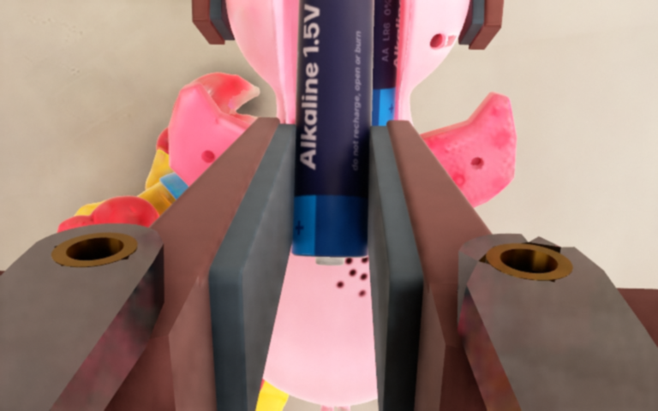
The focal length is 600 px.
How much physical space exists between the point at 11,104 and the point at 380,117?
26.3 centimetres

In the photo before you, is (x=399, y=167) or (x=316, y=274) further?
(x=316, y=274)

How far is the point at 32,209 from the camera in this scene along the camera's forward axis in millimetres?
334

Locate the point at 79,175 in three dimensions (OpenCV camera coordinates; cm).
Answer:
(-13.9, -1.7, 33.5)

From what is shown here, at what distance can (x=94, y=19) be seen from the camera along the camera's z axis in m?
0.343

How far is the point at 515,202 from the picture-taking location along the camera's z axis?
12.93 inches

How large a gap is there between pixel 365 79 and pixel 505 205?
0.787ft

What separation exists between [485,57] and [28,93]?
25.7 centimetres

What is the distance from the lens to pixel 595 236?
12.83 inches

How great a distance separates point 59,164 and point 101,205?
0.098m

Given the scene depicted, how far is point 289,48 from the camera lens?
163 millimetres

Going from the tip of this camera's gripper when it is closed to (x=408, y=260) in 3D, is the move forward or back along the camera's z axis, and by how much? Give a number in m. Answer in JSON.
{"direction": "back", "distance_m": 0.054}

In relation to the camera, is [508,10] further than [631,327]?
Yes

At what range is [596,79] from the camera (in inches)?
13.15

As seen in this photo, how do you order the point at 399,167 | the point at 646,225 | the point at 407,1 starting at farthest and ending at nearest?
the point at 646,225, the point at 407,1, the point at 399,167

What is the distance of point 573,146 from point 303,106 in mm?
264

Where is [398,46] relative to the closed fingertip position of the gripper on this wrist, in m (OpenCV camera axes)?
(0.018, -0.037, 0.050)

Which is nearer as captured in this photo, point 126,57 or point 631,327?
point 631,327

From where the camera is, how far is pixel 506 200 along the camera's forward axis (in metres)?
0.329

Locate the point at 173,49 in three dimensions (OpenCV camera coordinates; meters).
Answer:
(-0.088, -0.088, 0.341)

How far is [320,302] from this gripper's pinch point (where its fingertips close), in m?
0.052

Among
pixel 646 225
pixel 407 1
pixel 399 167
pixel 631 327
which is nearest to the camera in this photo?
pixel 631 327

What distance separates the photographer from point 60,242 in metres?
0.045

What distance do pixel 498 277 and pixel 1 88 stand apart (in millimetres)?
365

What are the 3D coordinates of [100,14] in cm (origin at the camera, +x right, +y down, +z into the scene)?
(-13.0, -10.8, 34.4)

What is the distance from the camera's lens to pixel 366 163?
107 mm

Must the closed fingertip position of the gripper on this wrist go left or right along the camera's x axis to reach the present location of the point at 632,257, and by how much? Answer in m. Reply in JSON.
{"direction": "right", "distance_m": 0.163}
